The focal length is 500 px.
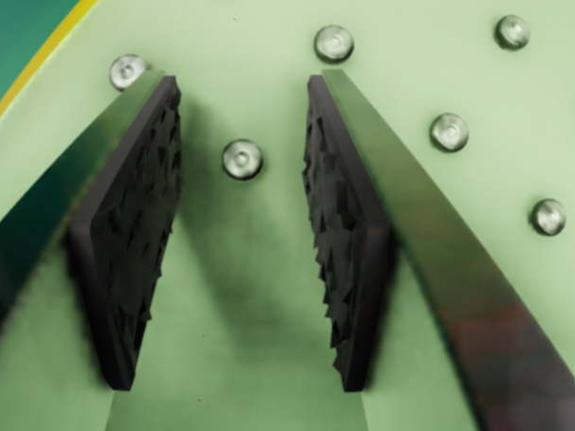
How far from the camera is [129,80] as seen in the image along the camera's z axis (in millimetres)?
99

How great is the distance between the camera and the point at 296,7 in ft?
0.349

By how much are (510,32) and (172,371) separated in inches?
4.24

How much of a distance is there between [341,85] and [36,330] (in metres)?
0.059

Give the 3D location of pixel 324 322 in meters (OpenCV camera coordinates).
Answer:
(0.008, 0.022, 0.103)

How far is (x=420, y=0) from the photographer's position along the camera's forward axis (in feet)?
0.356

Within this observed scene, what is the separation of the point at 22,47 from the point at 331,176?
90 mm

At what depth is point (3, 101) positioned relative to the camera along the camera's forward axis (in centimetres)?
10.4

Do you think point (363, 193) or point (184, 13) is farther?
point (184, 13)

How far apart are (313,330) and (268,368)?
0.012 m

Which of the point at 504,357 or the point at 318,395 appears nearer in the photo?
the point at 504,357

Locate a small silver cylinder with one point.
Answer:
(248,159)

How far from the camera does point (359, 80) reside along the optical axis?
0.349 ft

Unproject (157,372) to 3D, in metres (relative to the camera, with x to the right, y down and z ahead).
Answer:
(-0.027, 0.033, 0.101)

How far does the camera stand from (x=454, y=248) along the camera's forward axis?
0.038m

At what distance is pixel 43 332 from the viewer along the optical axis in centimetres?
3.5

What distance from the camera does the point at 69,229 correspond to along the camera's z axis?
1.62 inches

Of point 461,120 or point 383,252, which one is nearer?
point 383,252
